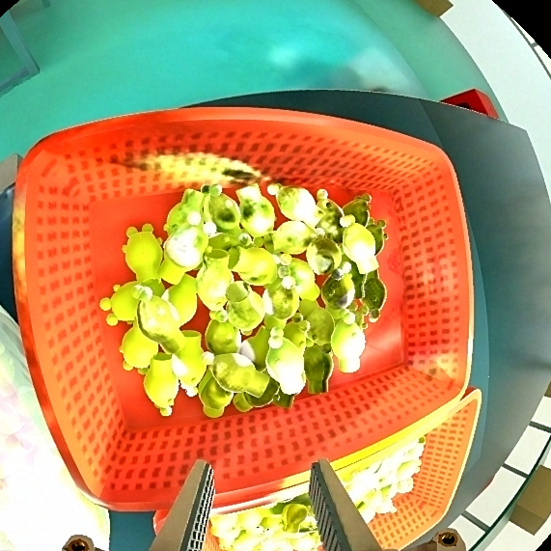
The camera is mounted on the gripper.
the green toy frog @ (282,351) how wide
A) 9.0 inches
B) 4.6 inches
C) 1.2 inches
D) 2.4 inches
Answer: C) 1.2 inches
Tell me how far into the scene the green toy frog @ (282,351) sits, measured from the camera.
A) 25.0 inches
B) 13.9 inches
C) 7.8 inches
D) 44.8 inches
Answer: C) 7.8 inches
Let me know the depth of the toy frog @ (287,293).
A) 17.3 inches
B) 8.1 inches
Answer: B) 8.1 inches
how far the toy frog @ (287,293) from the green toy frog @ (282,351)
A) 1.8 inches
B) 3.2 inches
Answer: A) 1.8 inches
